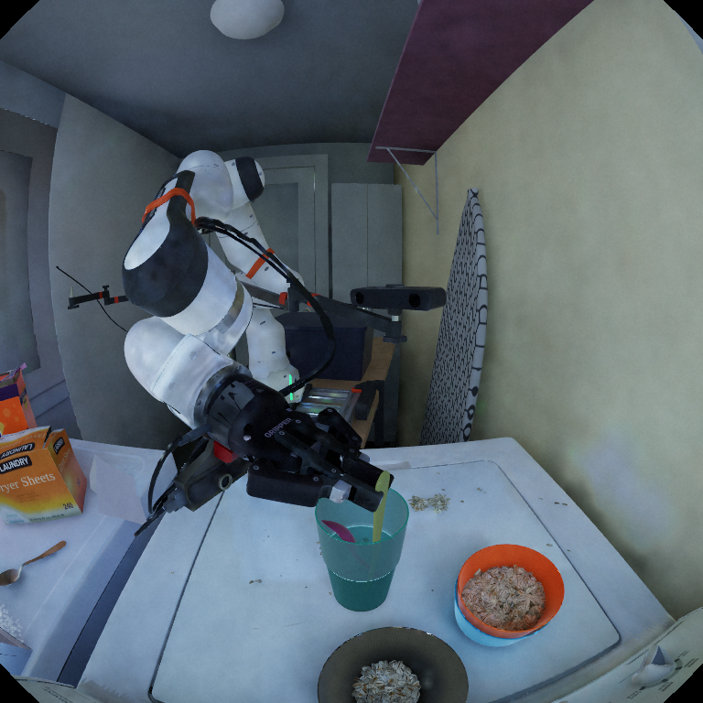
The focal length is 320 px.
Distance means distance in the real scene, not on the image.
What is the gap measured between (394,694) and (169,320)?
434mm

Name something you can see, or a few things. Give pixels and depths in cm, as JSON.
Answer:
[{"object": "metal bowl", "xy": [444, 665], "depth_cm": 18.4}, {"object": "orange bowl", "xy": [534, 562], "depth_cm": 27.2}, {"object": "green plastic knife", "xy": [381, 486], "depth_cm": 24.3}, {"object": "dryer sheet", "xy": [119, 499], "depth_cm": 39.2}, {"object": "orange fabric softener box", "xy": [35, 491], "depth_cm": 31.1}, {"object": "blue bowl", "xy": [465, 628], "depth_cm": 22.6}]

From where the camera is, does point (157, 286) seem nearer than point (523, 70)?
Yes

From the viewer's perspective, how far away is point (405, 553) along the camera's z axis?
1.194 feet

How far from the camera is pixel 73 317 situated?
1129 millimetres

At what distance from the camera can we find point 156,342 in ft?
1.037

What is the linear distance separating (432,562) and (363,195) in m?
1.982

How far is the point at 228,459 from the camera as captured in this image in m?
0.298

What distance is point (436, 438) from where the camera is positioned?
3.614 feet

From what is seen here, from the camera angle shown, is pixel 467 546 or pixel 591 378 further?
pixel 591 378

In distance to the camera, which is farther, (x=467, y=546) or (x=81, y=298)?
(x=81, y=298)

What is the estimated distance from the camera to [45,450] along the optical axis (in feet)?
1.064

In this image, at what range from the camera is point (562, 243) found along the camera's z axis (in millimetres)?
531

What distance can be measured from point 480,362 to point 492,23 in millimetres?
850

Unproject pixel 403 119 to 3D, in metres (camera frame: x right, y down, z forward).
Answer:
(0.180, -0.810, 0.919)

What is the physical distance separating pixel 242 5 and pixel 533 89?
90.6 cm

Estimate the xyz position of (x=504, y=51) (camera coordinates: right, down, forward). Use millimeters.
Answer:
(354, -693, 457)

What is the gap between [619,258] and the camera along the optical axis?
0.383 meters
